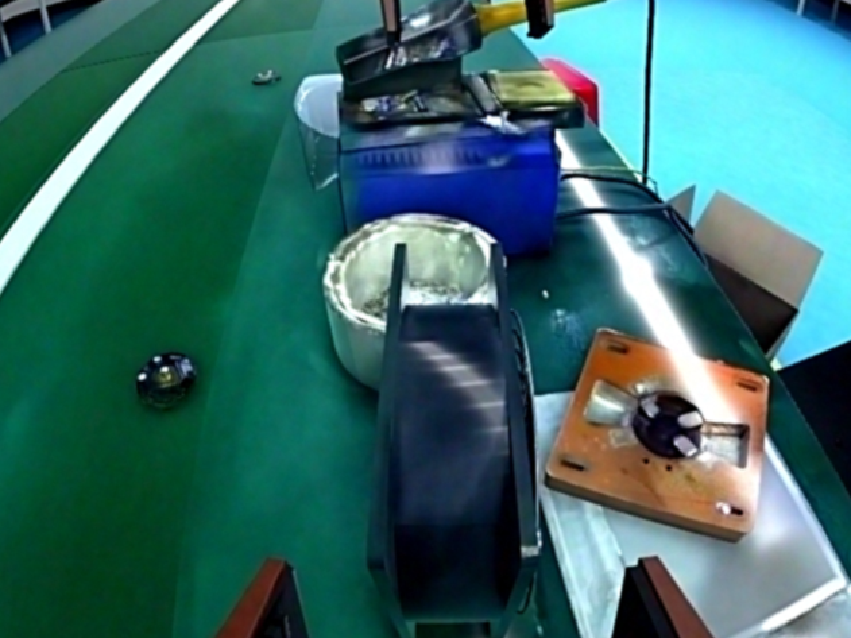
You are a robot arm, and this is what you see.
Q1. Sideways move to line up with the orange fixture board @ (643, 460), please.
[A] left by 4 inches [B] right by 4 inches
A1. B

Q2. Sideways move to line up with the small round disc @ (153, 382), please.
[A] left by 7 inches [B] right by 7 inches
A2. A

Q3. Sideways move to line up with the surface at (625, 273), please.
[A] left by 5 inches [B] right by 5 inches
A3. B

